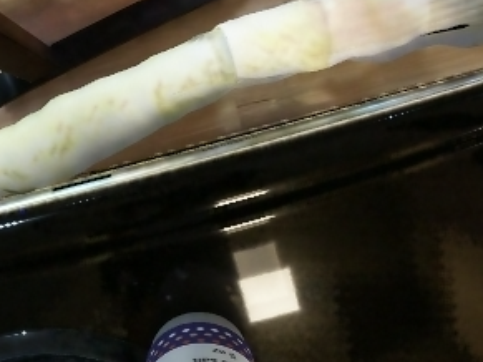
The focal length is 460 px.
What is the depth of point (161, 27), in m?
1.111
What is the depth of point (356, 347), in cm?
20.2
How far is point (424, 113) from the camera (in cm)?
19.6
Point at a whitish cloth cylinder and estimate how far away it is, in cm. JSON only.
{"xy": [301, 45], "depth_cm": 25.3}
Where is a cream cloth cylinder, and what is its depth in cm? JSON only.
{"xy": [24, 146], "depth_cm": 26.1}
